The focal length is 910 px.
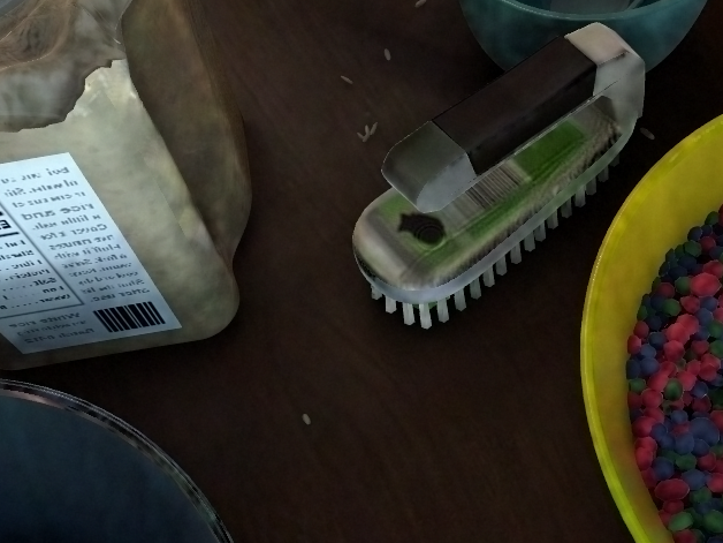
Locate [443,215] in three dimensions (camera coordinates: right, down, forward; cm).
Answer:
(2.5, -1.7, 27.9)

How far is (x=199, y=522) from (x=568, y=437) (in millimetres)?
117

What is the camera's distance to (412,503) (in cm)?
26.6

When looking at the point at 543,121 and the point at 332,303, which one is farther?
the point at 332,303

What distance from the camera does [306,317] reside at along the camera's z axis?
0.985 feet

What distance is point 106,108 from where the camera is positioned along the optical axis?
0.20 meters

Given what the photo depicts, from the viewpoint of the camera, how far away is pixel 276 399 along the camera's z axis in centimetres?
28.7

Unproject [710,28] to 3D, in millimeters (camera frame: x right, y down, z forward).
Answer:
(131, -91, 340)

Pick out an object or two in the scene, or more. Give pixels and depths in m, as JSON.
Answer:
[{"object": "scrub brush", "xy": [481, 172], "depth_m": 0.257}]

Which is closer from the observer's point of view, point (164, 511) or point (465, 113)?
point (164, 511)

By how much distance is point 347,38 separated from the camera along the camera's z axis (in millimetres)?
358

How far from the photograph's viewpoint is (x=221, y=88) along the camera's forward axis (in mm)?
290

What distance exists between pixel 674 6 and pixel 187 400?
0.19 meters

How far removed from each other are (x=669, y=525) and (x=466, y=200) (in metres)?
0.11

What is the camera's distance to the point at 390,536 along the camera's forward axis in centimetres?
26.2

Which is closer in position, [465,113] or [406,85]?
[465,113]

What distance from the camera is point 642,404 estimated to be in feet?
0.77

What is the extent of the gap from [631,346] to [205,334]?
5.22 inches
